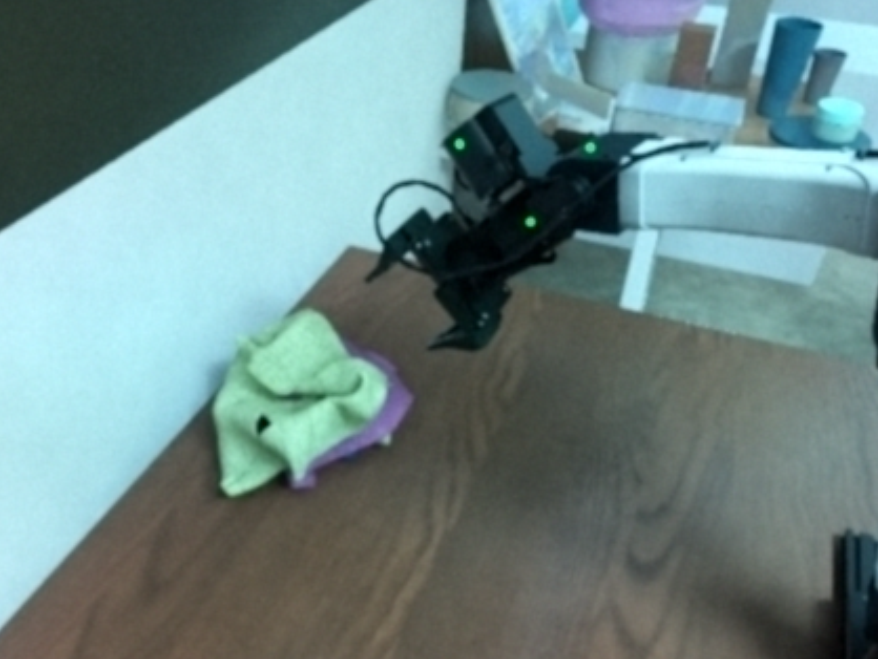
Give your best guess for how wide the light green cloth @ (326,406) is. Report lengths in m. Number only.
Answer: 0.18
